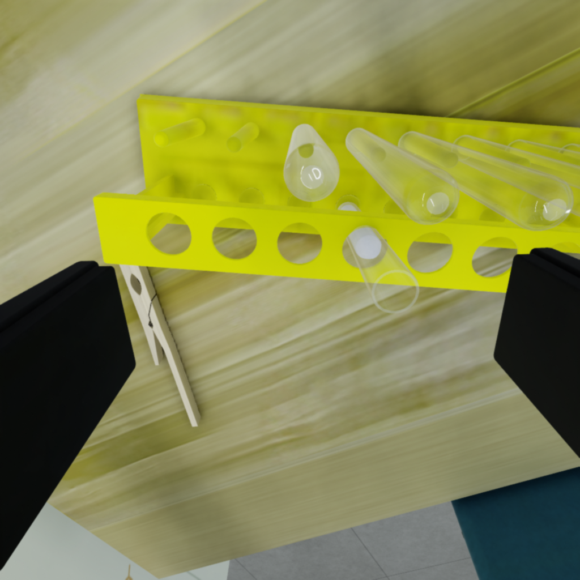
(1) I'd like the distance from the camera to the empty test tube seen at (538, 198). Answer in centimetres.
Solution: Approx. 9.8 centimetres.
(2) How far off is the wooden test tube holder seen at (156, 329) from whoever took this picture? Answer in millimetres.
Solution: Approx. 304 millimetres.
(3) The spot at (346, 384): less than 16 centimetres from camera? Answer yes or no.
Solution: No.
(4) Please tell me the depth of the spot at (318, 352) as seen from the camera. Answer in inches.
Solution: Approx. 12.8 inches.
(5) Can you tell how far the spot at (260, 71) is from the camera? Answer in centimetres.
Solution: Approx. 22.9 centimetres.
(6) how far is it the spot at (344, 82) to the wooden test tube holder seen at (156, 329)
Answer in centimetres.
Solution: Approx. 22.2 centimetres.
